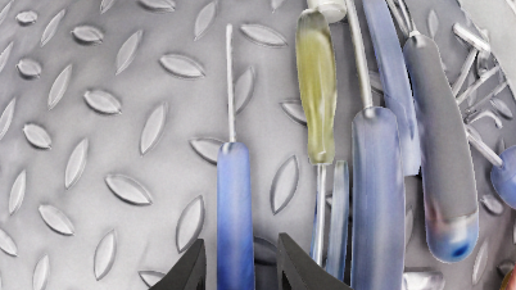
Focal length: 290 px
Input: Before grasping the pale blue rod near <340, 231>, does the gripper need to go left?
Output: no
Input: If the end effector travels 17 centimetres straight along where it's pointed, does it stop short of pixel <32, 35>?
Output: no
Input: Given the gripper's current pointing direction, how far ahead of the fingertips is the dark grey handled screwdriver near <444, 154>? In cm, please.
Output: 1.1 centimetres
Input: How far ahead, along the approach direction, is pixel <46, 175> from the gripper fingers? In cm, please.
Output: 3.0 centimetres
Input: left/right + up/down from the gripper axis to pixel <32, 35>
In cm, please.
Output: left by 14.0 centimetres, up by 8.8 centimetres
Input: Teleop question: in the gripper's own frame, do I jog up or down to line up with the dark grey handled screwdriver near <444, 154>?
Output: up
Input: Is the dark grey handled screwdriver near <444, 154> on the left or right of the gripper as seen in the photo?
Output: right
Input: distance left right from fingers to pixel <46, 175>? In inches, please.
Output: left by 4.1 inches
